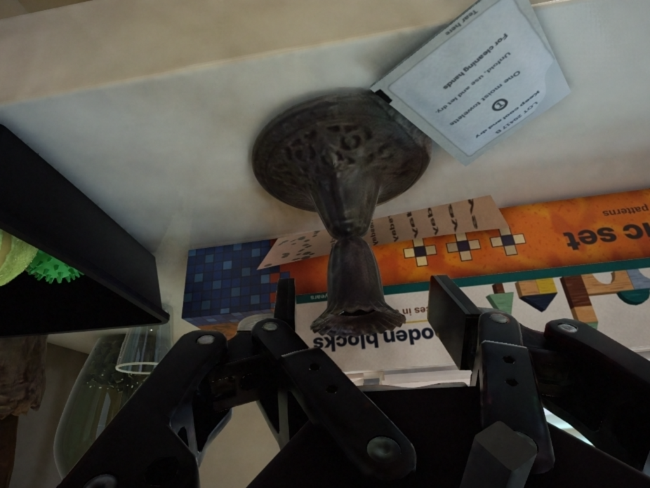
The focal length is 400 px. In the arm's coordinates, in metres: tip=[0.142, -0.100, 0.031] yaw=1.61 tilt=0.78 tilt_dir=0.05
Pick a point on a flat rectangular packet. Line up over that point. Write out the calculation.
Flat rectangular packet: pixel (494, 73)
Going straight down, the gripper lands at: (357, 256)
Error right in the image ≈ 0.053 m
Error up in the image ≈ 0.057 m
Image right, in the arm's axes = (cos(yaw), sin(yaw)) = (cos(1.61), sin(1.61)) = (-0.039, 0.999)
Image up, in the arm's axes = (-sin(yaw), cos(yaw)) = (-0.999, -0.039)
Move = error right * image right + error up * image up = 0.053 * (-0.039, 0.999) + 0.057 * (-0.999, -0.039) = (-0.059, 0.051) m
Goal = tip + move = (0.142, -0.100) + (-0.059, 0.051) = (0.083, -0.049) m
Distance to move = sqrt((-0.059)^2 + 0.051^2) = 0.078 m
Already lined up (within 0.02 m)? 0.078 >= 0.02, so no
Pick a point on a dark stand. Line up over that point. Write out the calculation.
Dark stand: pixel (354, 147)
Going straight down, the gripper lands at: (357, 256)
Error right in the image ≈ 0.001 m
Error up in the image ≈ 0.020 m
Image right, in the arm's axes = (cos(yaw), sin(yaw)) = (cos(1.61), sin(1.61)) = (-0.039, 0.999)
Image up, in the arm's axes = (-sin(yaw), cos(yaw)) = (-0.999, -0.039)
Move = error right * image right + error up * image up = 0.001 * (-0.039, 0.999) + 0.020 * (-0.999, -0.039) = (-0.020, 0.000) m
Goal = tip + move = (0.142, -0.100) + (-0.020, 0.000) = (0.122, -0.100) m
Distance to move = sqrt((-0.020)^2 + 0.000^2) = 0.02000 m
Already lined up (within 0.02 m)? 0.02000 >= 0.02, so no
